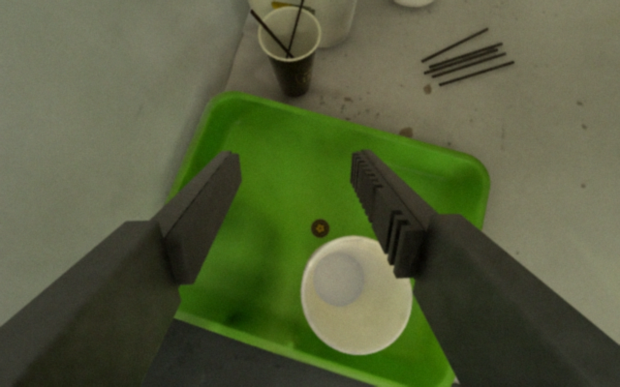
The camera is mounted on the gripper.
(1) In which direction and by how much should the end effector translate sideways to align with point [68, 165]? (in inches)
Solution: 6.7 in to the left
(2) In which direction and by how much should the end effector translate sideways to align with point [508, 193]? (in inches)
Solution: 11.3 in to the right
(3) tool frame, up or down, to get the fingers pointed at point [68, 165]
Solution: Down
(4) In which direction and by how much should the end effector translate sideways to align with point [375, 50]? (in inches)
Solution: 4.9 in to the right
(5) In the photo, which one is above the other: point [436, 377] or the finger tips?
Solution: The finger tips
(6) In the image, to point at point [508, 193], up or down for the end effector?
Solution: Down
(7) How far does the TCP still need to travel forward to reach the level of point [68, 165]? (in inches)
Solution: About 3.9 in
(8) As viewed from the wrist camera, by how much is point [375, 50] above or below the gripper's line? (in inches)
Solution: 2.3 in up
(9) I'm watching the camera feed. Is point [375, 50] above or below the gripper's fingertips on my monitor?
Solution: Above
